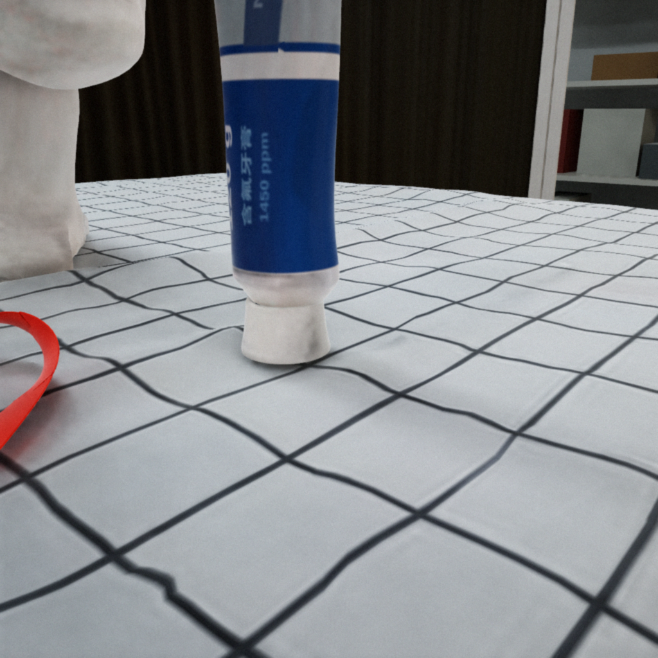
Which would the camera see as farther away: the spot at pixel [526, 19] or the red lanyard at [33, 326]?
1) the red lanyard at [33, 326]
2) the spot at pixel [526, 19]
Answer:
2)
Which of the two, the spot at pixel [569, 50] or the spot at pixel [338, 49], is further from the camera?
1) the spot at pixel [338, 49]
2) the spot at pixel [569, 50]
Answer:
2)
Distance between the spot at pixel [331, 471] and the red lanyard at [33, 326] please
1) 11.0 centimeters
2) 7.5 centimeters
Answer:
1)
